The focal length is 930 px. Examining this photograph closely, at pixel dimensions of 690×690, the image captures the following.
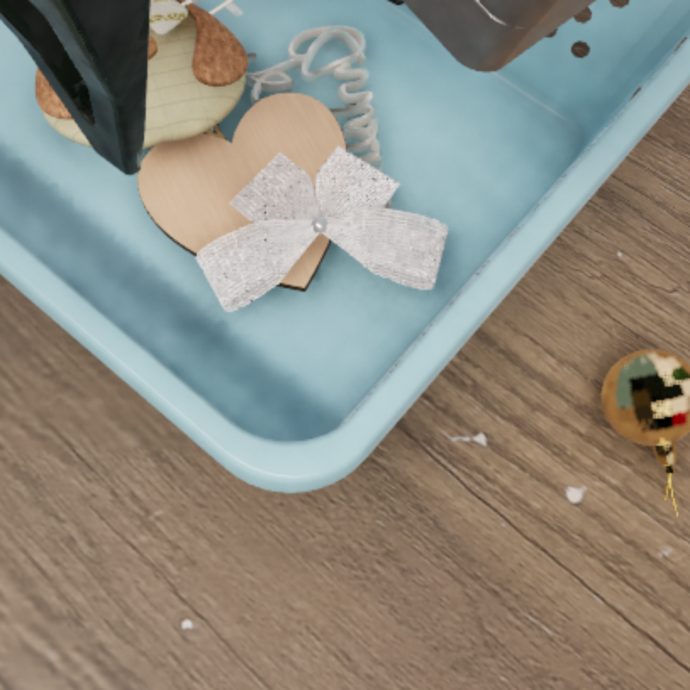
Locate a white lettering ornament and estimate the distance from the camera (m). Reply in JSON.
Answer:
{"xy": [270, 80], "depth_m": 0.351}

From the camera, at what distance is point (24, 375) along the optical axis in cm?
30.0

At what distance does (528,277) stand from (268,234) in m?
0.093

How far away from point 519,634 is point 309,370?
0.341 feet

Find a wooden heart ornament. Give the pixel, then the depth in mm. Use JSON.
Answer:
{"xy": [185, 207], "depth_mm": 322}

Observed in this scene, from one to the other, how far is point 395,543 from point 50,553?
0.347 feet

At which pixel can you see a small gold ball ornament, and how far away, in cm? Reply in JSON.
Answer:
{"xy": [663, 385], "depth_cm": 28.6}

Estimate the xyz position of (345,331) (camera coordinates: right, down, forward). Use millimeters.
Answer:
(0, -5, 314)

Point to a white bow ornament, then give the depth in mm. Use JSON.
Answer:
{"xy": [404, 251], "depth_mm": 303}

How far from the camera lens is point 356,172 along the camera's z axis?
1.062 ft

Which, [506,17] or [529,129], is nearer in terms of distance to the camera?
[506,17]

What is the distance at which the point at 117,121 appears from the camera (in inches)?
7.63

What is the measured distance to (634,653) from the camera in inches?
11.08

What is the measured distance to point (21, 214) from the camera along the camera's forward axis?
1.054ft

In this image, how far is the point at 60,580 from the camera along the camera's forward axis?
275 mm

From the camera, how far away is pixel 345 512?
29.1cm

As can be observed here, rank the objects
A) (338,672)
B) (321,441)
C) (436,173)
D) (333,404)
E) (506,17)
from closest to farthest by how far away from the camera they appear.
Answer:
(506,17)
(321,441)
(338,672)
(333,404)
(436,173)

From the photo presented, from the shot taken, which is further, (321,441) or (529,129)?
(529,129)

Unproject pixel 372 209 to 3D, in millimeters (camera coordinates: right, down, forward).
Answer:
(9, -45, 310)

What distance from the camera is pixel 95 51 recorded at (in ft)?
0.542

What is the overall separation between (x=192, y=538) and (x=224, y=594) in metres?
0.020
